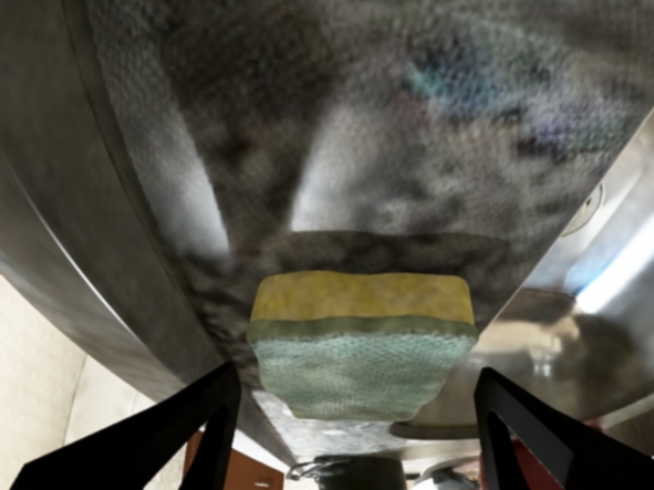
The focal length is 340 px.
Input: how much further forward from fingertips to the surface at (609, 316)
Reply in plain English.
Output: About 8.0 in.
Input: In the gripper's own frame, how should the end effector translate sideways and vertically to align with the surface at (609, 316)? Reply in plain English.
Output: Go 12.3 in right and 4.4 in down.
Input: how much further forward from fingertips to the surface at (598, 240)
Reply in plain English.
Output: About 8.1 in.
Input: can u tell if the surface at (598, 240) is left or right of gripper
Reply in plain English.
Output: Right, judging by the image.
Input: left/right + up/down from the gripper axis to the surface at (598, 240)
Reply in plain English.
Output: Move 10.1 in right and 0.6 in down.
